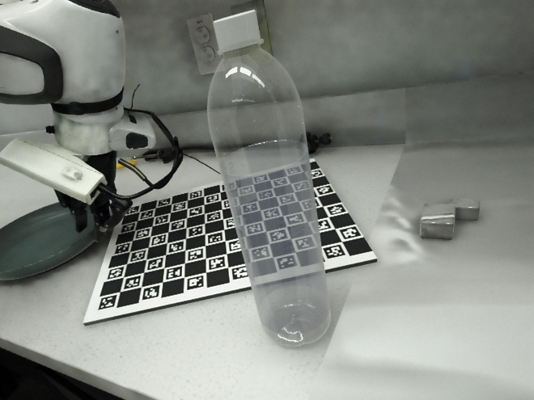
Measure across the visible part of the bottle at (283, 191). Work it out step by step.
True size ~ 6.9 cm
Edge pixels: (229, 205), (313, 184)
Size in pixels = sqrt((313 - 229)**2 + (205 - 184)**2) = 87 px
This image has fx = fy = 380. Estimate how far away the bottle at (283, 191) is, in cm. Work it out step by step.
Distance = focal length * true size / size in pixels = 380 * 6.9 / 87 = 30.1 cm
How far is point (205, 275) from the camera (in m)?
0.502
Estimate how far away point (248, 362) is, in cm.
37.7
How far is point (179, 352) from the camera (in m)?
0.411
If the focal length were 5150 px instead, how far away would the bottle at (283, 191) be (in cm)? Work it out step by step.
Distance = focal length * true size / size in pixels = 5150 * 6.9 / 87 = 408.4 cm
